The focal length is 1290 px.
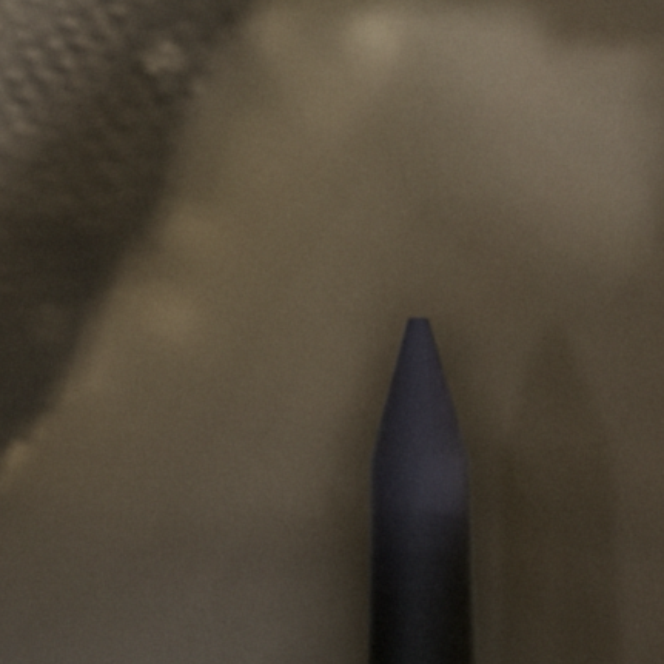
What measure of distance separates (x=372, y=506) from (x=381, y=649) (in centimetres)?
1.2

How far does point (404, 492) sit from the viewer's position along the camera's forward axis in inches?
4.17

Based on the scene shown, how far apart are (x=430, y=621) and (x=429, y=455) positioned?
14 mm

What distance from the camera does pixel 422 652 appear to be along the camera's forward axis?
4.07 inches

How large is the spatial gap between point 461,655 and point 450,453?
0.65 inches

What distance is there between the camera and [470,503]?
10.8cm

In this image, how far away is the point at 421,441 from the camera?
10.7cm

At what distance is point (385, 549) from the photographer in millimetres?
106

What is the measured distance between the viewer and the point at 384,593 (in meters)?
0.105

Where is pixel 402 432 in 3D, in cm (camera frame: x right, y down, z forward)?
(0.6, 0.8, 10.8)

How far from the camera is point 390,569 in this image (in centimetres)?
10.5

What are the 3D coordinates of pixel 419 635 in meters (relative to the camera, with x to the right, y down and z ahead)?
(0.007, 0.025, 0.104)

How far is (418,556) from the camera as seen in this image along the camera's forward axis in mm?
105
